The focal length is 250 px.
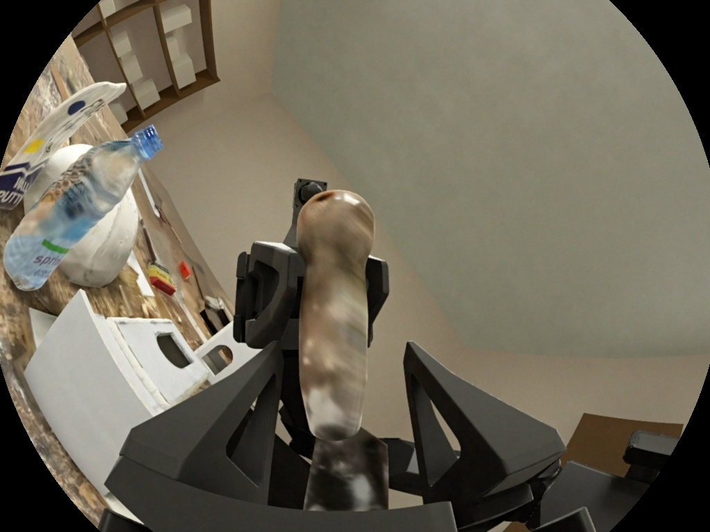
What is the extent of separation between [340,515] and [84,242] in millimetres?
390

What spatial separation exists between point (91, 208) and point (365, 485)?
0.959ft

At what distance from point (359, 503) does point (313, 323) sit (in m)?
0.105

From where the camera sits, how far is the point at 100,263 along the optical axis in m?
0.230

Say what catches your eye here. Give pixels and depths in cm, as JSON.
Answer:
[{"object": "clear plastic water bottle", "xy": [95, 178], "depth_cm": 12.5}, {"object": "yellow red small box", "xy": [159, 276], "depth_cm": 52.2}, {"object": "scraper", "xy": [340, 376], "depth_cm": 8.6}]

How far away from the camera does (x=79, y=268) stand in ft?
0.636

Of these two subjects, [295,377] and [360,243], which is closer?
[360,243]

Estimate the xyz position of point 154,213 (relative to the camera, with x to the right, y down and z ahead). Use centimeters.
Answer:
(-90.0, -23.9, 87.7)

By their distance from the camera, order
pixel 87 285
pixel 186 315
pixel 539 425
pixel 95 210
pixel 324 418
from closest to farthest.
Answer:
pixel 539 425, pixel 324 418, pixel 95 210, pixel 87 285, pixel 186 315

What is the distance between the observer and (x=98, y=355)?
0.333ft

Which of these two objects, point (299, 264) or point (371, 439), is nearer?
point (371, 439)

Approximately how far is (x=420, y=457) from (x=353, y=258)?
0.084m

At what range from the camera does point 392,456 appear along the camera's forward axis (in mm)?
336

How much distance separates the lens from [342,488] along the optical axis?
0.095 meters

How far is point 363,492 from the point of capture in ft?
0.305

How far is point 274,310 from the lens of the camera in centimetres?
10.3

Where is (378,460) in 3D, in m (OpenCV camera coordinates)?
(0.011, 0.093, 0.096)

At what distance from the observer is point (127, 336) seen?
153mm
